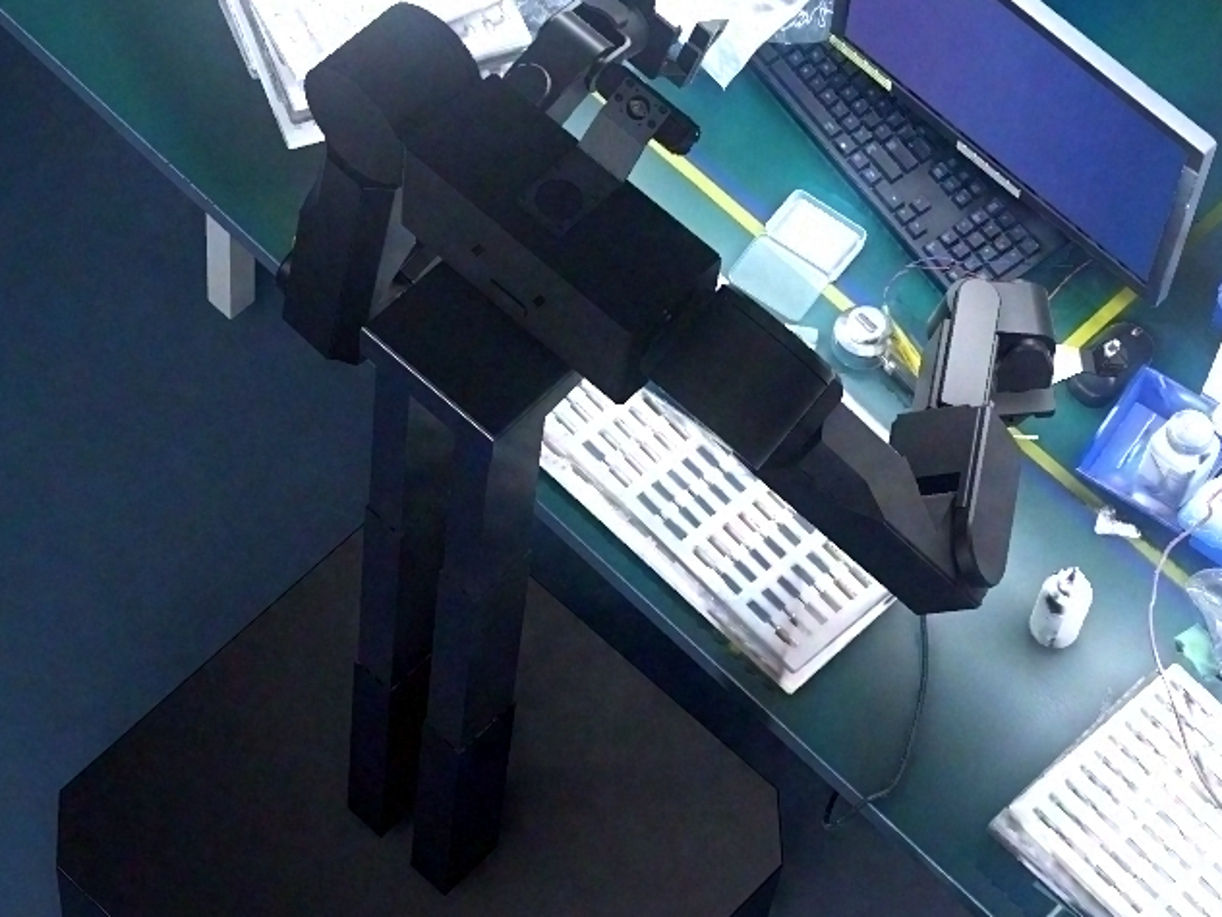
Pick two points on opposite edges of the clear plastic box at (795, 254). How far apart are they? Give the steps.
Physical size ≈ 8.6 cm
Edges: (765, 230), (831, 282)
Size in pixels = √((831 − 765)² + (282 − 230)²) = 84 px
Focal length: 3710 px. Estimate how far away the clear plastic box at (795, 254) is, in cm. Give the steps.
Distance = focal length × physical size ÷ size in pixels = 3710 × 8.6 ÷ 84 = 379.8 cm
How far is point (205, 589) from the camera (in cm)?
434.5
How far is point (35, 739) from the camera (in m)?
4.23
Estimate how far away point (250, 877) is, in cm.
390.2
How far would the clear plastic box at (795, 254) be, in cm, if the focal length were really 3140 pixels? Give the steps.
Distance = focal length × physical size ÷ size in pixels = 3140 × 8.6 ÷ 84 = 321.5 cm
